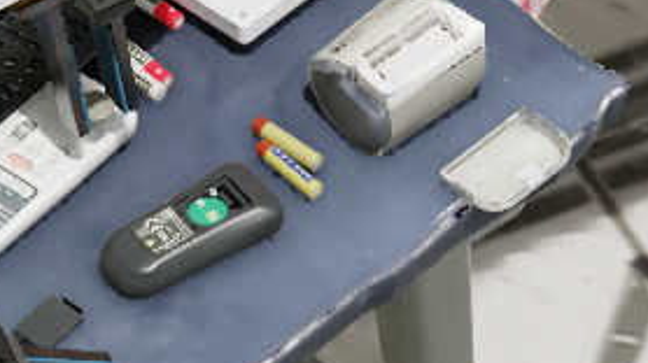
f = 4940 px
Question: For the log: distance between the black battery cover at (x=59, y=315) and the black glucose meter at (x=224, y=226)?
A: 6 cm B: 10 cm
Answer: B

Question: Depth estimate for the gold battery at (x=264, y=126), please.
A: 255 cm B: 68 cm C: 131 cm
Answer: A

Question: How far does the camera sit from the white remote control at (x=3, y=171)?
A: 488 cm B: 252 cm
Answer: B

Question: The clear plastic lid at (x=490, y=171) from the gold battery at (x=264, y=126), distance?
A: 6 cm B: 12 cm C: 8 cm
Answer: B

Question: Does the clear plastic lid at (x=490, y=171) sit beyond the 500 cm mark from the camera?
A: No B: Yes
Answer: A

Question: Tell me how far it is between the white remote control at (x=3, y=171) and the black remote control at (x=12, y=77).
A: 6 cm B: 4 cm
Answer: A

